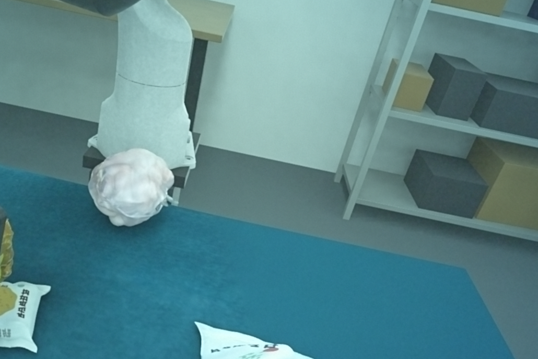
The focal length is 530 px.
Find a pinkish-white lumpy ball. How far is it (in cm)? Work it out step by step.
Pixel: (129, 196)
Opposite edges: (95, 204), (168, 168)
Apparent size = √((168 − 95)² + (204 − 168)²) = 81 px
Physical size ≈ 11.1 cm
Depth = focal length × physical size ÷ apparent size = 530 × 11.1 ÷ 81 = 72.6 cm
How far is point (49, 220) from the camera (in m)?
0.715
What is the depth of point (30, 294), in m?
0.550
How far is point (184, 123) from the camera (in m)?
0.853
